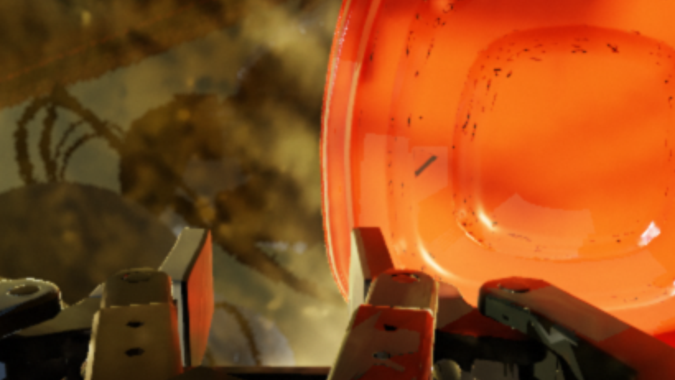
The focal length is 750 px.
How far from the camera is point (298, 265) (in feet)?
0.85

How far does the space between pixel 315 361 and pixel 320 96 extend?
0.309 feet

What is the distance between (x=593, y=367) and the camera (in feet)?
0.36

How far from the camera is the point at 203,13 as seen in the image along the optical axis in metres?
0.24

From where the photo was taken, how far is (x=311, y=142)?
9.76 inches

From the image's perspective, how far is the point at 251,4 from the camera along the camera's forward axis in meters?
0.24

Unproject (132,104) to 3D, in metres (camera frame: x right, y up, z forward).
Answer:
(-0.067, 0.028, 0.243)

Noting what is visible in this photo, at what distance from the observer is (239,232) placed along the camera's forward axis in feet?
0.83

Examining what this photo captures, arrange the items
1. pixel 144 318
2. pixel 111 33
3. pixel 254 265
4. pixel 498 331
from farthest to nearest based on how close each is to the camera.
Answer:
pixel 254 265 → pixel 111 33 → pixel 498 331 → pixel 144 318

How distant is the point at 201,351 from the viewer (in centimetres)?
15.7

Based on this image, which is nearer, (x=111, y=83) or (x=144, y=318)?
(x=144, y=318)

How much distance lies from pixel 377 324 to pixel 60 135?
0.569ft

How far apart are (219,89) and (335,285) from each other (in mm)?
78

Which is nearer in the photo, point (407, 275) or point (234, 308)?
point (407, 275)

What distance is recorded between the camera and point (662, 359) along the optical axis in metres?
0.10

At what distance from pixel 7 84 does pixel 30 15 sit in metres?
0.02

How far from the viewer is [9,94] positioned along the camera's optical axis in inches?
9.47

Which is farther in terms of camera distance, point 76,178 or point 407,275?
point 76,178

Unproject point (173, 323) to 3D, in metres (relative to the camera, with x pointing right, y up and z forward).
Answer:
(-0.023, -0.019, 0.105)

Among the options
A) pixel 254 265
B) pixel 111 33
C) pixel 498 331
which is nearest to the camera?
pixel 498 331

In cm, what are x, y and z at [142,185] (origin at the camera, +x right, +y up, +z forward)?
(-6.5, 0.2, 24.9)

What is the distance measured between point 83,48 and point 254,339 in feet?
0.38
